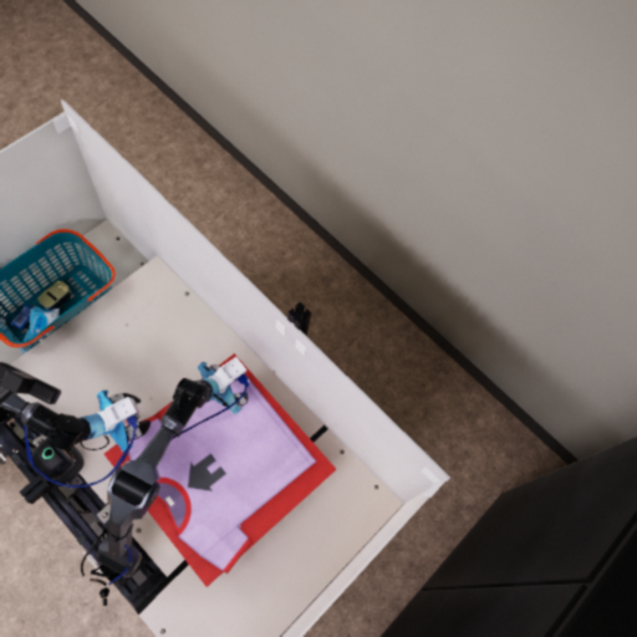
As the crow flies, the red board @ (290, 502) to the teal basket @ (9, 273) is 1.11 m.
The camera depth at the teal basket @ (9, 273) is 1.97 m.
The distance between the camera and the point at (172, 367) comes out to 1.93 m.
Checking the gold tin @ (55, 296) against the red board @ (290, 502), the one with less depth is the red board.
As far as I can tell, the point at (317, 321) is 2.91 m from the camera.
